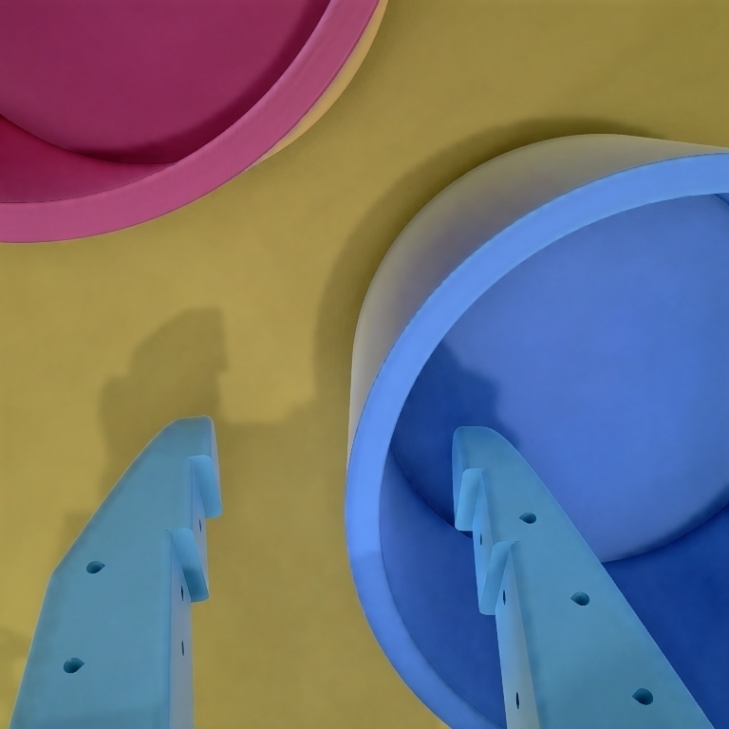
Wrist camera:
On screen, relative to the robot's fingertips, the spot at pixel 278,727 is lower.
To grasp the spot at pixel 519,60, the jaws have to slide right.
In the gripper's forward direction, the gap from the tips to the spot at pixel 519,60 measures 6.3 cm.
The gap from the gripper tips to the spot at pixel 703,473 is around 8.3 cm.
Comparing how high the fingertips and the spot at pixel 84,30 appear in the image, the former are lower.
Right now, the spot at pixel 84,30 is 7.5 cm from the gripper tips.
